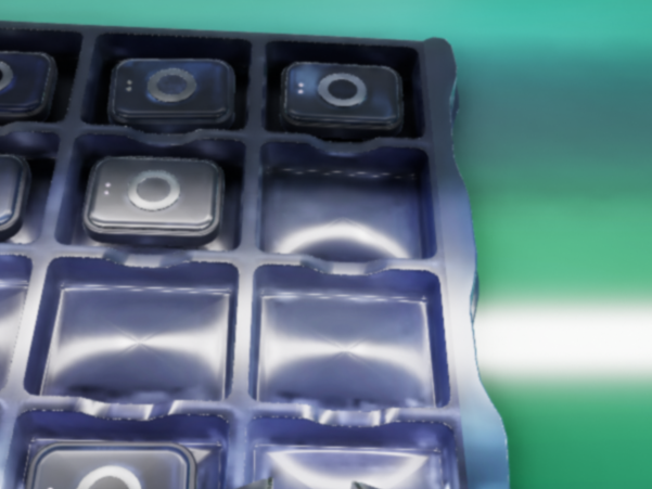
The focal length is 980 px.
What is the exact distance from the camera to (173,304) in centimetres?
35.3

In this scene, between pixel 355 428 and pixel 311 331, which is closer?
pixel 355 428

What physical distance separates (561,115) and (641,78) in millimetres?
50

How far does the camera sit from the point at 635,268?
38.9 cm

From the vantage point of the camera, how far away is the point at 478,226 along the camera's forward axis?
1.301 feet

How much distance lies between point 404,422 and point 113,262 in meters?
0.117

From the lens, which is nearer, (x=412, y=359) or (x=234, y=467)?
(x=234, y=467)

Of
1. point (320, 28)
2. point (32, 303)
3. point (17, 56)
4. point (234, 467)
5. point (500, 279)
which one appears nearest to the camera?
point (234, 467)

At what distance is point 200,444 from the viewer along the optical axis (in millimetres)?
321

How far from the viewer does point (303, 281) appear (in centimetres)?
35.7

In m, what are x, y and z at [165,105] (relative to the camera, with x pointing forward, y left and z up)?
(0.397, 0.065, 0.056)

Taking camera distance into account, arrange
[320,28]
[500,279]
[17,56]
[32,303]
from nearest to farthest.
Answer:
[32,303] → [500,279] → [17,56] → [320,28]

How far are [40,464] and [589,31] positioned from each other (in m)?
0.325

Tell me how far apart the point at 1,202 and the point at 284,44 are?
14.0cm

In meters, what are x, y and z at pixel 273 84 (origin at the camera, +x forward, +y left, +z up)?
(0.427, 0.023, 0.070)

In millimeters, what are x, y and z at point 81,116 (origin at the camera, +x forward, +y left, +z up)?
(392, 98, 51)

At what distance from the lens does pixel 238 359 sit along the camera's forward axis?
1.067 ft

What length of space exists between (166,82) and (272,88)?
0.048 metres

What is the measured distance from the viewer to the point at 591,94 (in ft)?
1.469

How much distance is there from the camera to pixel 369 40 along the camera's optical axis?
0.427 m

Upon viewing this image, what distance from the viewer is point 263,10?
1.537 feet

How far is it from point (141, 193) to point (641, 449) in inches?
7.91

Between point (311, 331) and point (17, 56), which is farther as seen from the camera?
point (17, 56)
